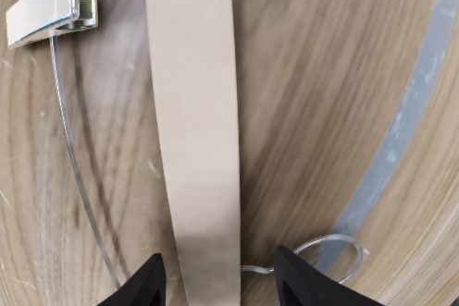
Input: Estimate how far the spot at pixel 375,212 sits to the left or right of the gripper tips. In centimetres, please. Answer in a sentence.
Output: For the fingers to line up with the spot at pixel 375,212, the hand should shift 8.8 cm right.
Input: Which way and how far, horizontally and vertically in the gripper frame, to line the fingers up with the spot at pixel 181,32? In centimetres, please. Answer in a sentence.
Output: The in-plane displacement from the gripper axis to the spot at pixel 181,32 amounts to 1.2 cm left and 8.6 cm up.
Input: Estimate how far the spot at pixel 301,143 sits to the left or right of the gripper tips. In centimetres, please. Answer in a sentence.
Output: For the fingers to line up with the spot at pixel 301,143, the hand should shift 3.6 cm right.
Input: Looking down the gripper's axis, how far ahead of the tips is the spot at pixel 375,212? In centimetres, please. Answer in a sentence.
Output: Ignoring sideways offset, the spot at pixel 375,212 is ahead of the fingertips along the tool axis by 2.3 cm.
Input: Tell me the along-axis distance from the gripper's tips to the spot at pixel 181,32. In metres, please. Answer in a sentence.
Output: The fingertips would draw even with the spot at pixel 181,32 after a forward move of 0.006 m.
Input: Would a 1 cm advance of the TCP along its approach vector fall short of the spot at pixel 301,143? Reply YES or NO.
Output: YES
